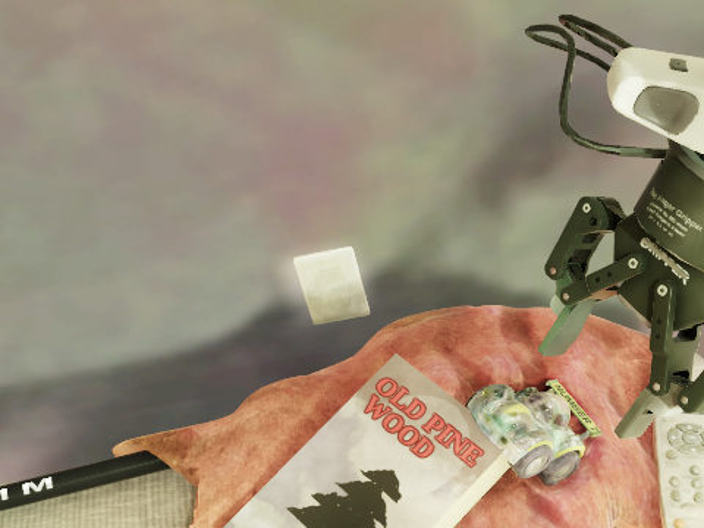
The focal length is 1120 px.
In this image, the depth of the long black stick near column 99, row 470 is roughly 82 centimeters.
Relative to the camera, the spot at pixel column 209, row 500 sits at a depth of 76 centimeters.
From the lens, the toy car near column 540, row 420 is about 71 centimeters away.
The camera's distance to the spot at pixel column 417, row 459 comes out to 71 centimeters.
